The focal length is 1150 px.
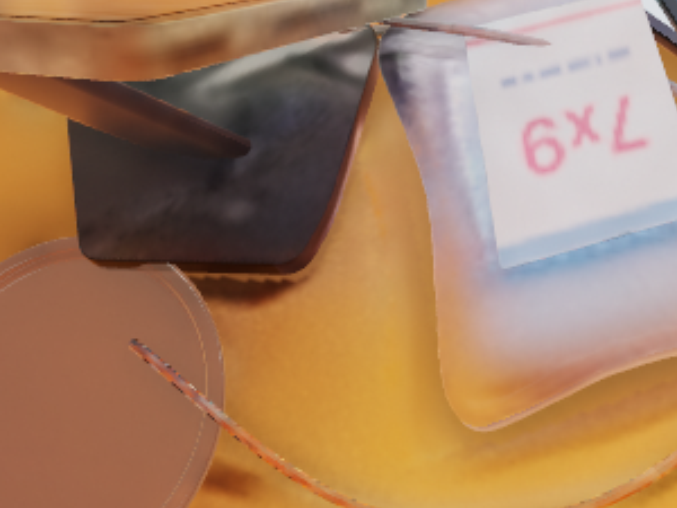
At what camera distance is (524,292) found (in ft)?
1.12

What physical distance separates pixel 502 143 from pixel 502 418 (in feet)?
0.28

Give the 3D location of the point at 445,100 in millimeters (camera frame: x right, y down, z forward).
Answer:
(35, -50, 379)

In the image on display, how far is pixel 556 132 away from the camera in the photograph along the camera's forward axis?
1.171 ft

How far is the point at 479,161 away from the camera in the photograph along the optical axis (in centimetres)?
36.5

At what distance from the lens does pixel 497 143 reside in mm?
361

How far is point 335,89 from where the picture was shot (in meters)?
0.41

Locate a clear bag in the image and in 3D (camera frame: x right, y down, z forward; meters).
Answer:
(608, 202), at (0.078, -0.015, 0.343)

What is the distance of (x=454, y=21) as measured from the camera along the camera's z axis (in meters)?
0.39

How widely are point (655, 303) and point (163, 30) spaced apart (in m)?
0.17

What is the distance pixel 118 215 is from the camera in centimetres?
41.1

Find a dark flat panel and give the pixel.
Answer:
(231, 73)

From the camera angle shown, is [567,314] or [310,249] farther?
[310,249]

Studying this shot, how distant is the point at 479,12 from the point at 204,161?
109 millimetres

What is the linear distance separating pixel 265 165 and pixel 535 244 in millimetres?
105

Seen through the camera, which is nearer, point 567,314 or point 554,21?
point 567,314

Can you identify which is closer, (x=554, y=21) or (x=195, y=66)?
(x=195, y=66)

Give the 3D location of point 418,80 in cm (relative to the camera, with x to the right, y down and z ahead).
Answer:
(2.7, -5.8, 38.5)

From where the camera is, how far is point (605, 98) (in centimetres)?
35.7
